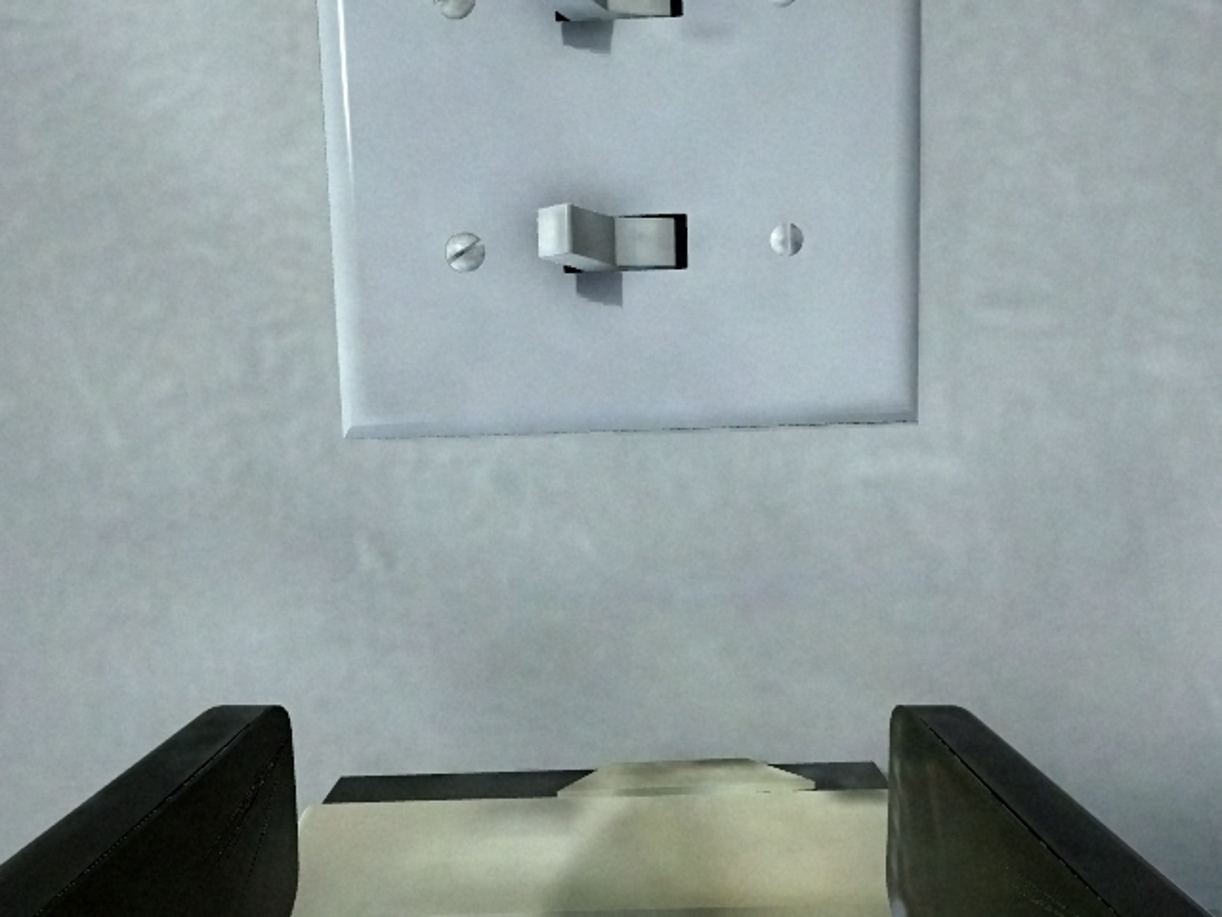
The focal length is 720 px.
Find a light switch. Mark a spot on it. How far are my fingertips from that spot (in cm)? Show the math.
Where the fingertips would meet: at (591, 770), depth ≈ 7.6 cm
Light switch: at (617, 249), depth ≈ 13.4 cm
Ahead = object depth - fingertip depth = 13.4 - 7.6 = 5.8 cm
Right of the fingertips ≈ 0.3 cm
Down from the fingertips ≈ -7.2 cm
Straight-line distance = sqrt(ahead^2 + right^2 + down^2) = sqrt(5.8^2 + 0.3^2 + (-7.2)^2) = 9.3 cm
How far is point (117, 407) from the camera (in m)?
0.143
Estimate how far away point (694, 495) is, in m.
0.144
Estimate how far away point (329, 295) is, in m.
0.141
